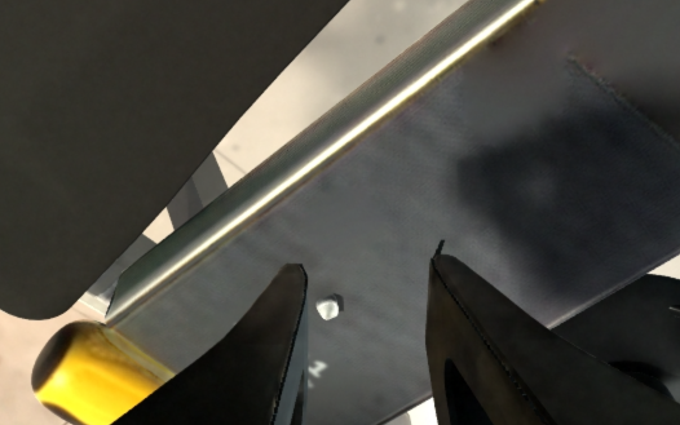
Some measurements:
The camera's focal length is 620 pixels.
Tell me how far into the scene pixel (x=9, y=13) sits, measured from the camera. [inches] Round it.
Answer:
6 inches from the camera.
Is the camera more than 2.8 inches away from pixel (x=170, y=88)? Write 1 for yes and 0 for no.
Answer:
1
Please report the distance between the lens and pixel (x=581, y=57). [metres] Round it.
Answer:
Approximately 0.15 metres.
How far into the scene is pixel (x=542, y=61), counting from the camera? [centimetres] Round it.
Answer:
Close to 15 centimetres.
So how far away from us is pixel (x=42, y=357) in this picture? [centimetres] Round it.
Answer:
I'd say 20 centimetres.
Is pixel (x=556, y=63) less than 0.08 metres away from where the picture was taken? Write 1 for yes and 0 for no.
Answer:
0
